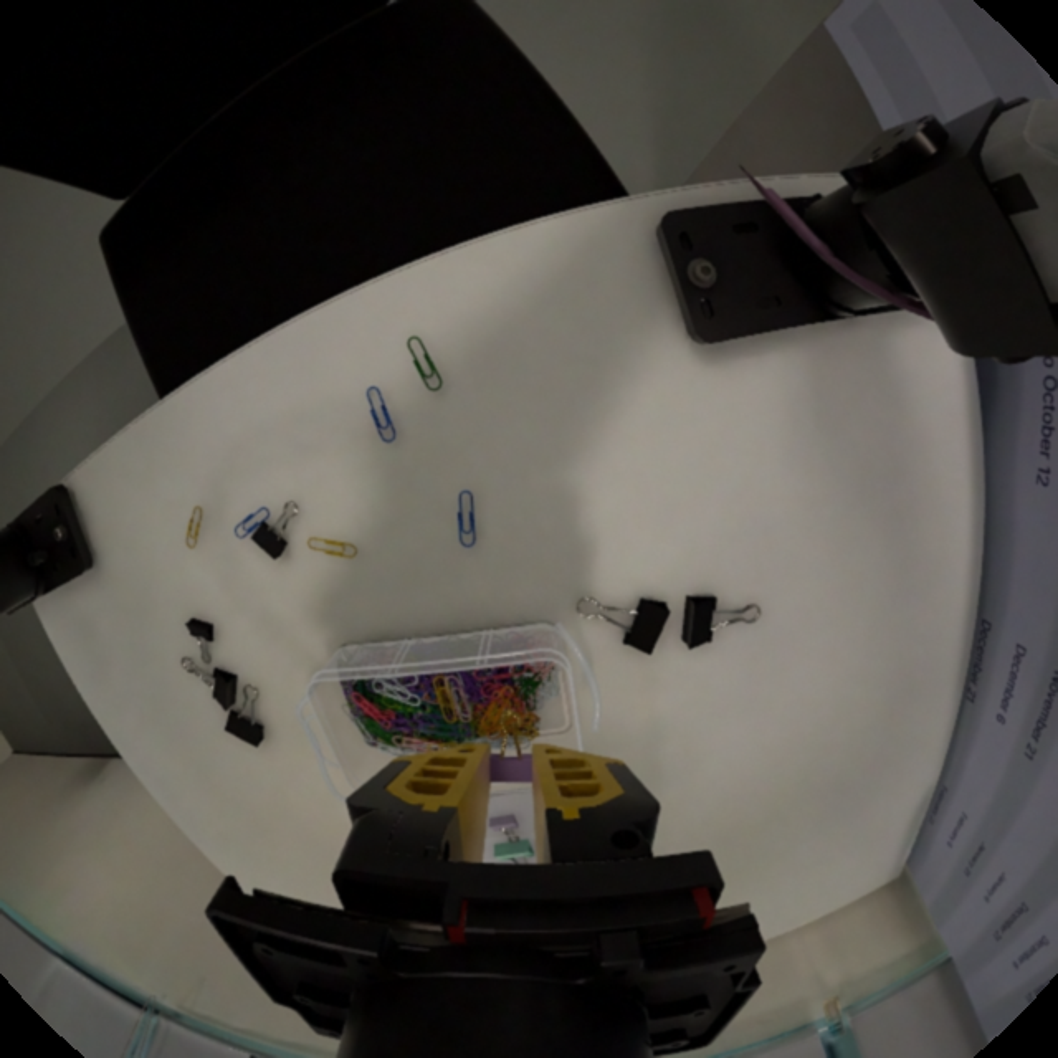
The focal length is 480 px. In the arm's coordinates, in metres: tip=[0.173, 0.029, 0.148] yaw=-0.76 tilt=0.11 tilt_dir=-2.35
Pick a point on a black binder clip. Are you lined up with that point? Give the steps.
Black binder clip: at (696, 632)
Going straight down, the gripper lands at: (516, 654)
Error right in the picture ≈ 0.100 m
Error up in the picture ≈ -0.008 m (as if seen from straight overhead; perspective puts the point's pixel above the landing spot)
Picture right, in the arm's axes = (cos(yaw), sin(yaw)) = (cos(-0.76), sin(-0.76)) = (0.725, -0.689)
Picture up, in the arm's axes = (-sin(yaw), cos(yaw)) = (0.689, 0.725)
Move = error right × picture right + error up × picture up = 0.100 × (0.725, -0.689) + (-0.008) × (0.689, 0.725) = (0.067, -0.075) m
Target = tip + move = (0.173, 0.029) + (0.067, -0.075) = (0.240, -0.046) m
Length of the move = √(0.067² + (-0.075)²) = 0.101 m
Lined up (within 0.02 m)? 0.101 ≥ 0.02, so no
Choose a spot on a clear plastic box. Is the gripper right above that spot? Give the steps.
Clear plastic box: at (412, 652)
Going straight down, the gripper lands at: (516, 654)
Error right in the picture ≈ -0.056 m
Error up in the picture ≈ -0.013 m
Picture right, in the arm's axes = (cos(yaw), sin(yaw)) = (cos(-0.76), sin(-0.76)) = (0.725, -0.689)
Picture up, in the arm's axes = (-sin(yaw), cos(yaw)) = (0.689, 0.725)
Move = error right × picture right + error up × picture up = -0.056 × (0.725, -0.689) + (-0.013) × (0.689, 0.725) = (-0.050, 0.029) m
Target = tip + move = (0.173, 0.029) + (-0.050, 0.029) = (0.123, 0.058) m
Length of the move = √((-0.050)² + 0.029²) = 0.058 m
Lined up (within 0.02 m)? 0.058 ≥ 0.02, so no
